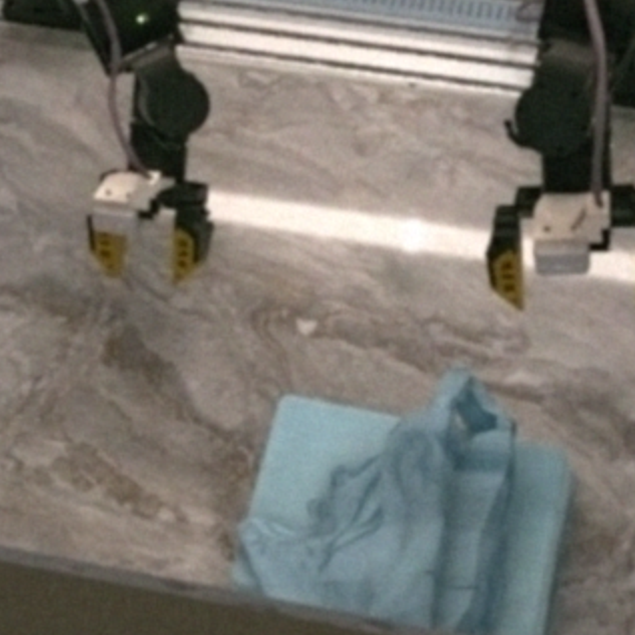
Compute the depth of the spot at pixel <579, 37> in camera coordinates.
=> 1.07 metres.
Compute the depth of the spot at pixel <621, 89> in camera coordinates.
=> 1.44 metres.
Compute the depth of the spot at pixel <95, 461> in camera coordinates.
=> 1.36 metres.
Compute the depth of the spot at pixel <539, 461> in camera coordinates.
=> 1.22 metres.
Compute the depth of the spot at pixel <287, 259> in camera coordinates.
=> 1.43 metres.
